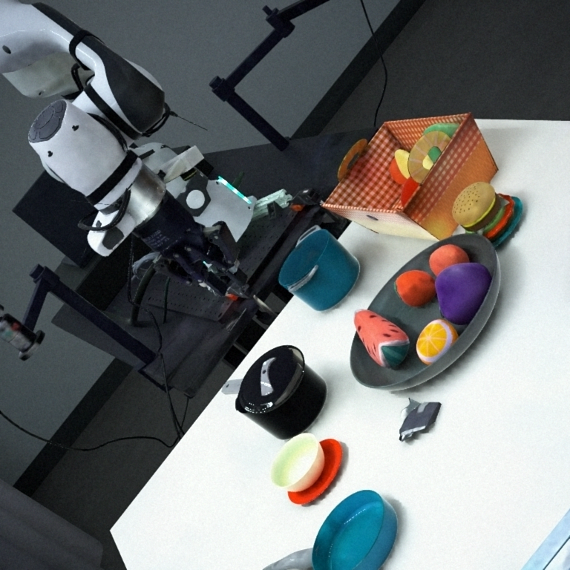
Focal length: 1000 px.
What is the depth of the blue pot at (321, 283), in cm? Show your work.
True size ≈ 10.9 cm
Opposite edges: (299, 298), (340, 243)
Size in the image = √((340 - 299)² + (298 - 243)²) = 69 px
Depth = focal length · true size / size in the image = 1000 · 10.9 / 69 = 158.0 cm
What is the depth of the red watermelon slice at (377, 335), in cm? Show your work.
True size ≈ 4.8 cm
Opposite edges: (366, 348), (391, 322)
Size in the image = √((391 - 366)² + (348 - 322)²) = 36 px
Depth = focal length · true size / size in the image = 1000 · 4.8 / 36 = 133.3 cm
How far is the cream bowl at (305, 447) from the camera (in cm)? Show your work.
True size ≈ 8.1 cm
Opposite edges: (285, 490), (313, 434)
Size in the image = √((313 - 285)² + (490 - 434)²) = 63 px
Depth = focal length · true size / size in the image = 1000 · 8.1 / 63 = 128.6 cm
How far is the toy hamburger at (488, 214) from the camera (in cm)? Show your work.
True size ≈ 7.8 cm
Opposite edges: (458, 196), (508, 226)
Size in the image = √((508 - 458)² + (226 - 196)²) = 58 px
Depth = focal length · true size / size in the image = 1000 · 7.8 / 58 = 134.5 cm
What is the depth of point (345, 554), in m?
1.147
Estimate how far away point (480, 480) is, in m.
1.054
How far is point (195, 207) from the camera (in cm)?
184.7
